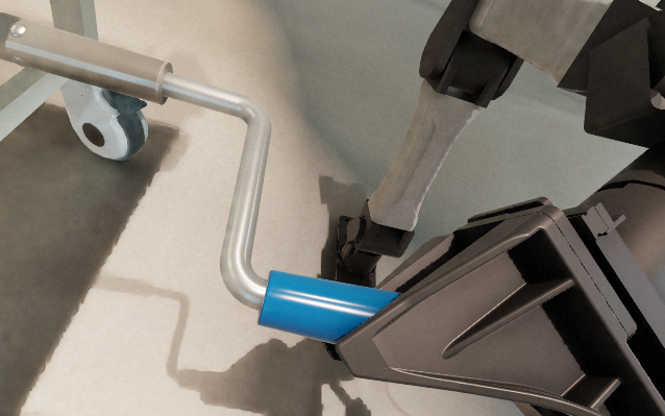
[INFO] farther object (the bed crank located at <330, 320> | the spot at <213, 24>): spot at <213, 24>
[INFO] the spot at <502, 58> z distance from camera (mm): 414
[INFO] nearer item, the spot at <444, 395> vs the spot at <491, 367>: spot at <491, 367>
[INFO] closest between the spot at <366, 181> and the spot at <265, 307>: spot at <265, 307>
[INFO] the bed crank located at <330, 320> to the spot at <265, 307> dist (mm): 23
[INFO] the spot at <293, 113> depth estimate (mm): 946
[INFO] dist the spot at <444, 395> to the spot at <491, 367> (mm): 513
